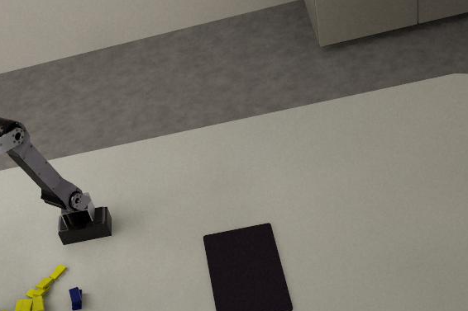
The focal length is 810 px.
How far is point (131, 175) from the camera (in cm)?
207.4
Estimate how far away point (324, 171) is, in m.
1.907
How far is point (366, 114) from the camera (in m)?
2.001
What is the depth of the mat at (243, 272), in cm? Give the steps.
True size ≈ 15.6 cm
Endpoints: (210, 279), (281, 266)
Apparent size = √((281 − 210)² + (279 − 266)²) = 72 px
Distance from the camera = focal length × true size / apparent size = 810 × 15.6 / 72 = 175.5 cm
